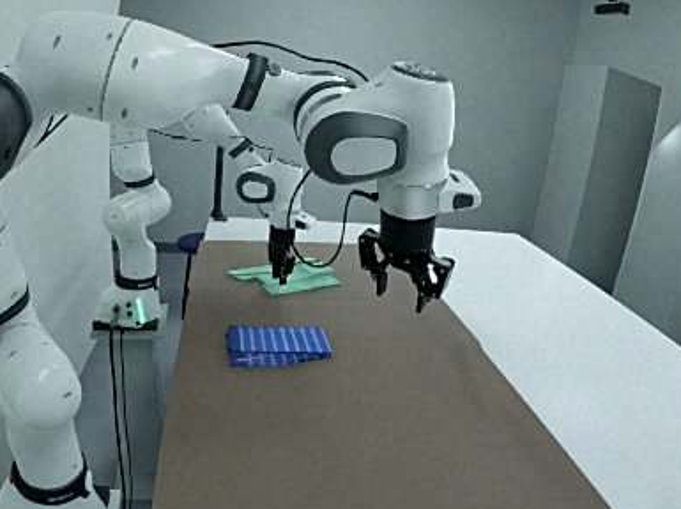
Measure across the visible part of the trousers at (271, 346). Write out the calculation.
Physical size ≈ 24.1 cm
Edge pixels: (226, 346), (328, 346)
Apparent size = 328 - 226 = 102 px
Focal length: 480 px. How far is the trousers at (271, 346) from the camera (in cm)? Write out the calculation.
Depth = focal length · physical size / apparent size = 480 · 24.1 / 102 = 113.4 cm
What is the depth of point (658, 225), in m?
2.121
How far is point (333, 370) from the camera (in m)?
1.071
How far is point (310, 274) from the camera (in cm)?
152.5
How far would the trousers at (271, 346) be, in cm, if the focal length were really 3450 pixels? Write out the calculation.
Depth = focal length · physical size / apparent size = 3450 · 24.1 / 102 = 815.1 cm
